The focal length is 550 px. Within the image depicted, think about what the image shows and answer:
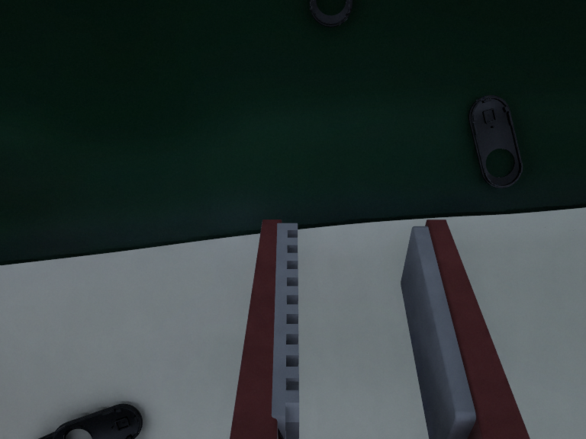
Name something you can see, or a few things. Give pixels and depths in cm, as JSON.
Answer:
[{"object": "black shell", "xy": [489, 126], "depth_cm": 19.1}]

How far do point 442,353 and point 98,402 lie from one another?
0.156 m

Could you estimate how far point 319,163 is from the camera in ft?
0.639

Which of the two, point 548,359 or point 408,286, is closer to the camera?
point 408,286

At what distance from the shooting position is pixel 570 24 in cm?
18.8

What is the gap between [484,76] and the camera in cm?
19.0

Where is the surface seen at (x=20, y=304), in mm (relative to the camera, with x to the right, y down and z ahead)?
(-98, 30, 197)

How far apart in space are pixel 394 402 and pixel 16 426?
139 mm

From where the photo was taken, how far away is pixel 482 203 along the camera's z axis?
196 mm

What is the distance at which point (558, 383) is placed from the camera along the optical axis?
0.199 metres

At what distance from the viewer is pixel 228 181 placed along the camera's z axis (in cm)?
19.6

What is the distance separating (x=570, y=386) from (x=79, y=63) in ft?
0.684

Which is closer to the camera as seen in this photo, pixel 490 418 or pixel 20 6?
pixel 490 418

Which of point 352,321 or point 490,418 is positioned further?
point 352,321

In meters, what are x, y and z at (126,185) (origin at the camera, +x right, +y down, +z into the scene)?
(-0.059, -0.012, 0.197)

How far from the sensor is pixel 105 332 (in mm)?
198

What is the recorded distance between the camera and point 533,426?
202 millimetres
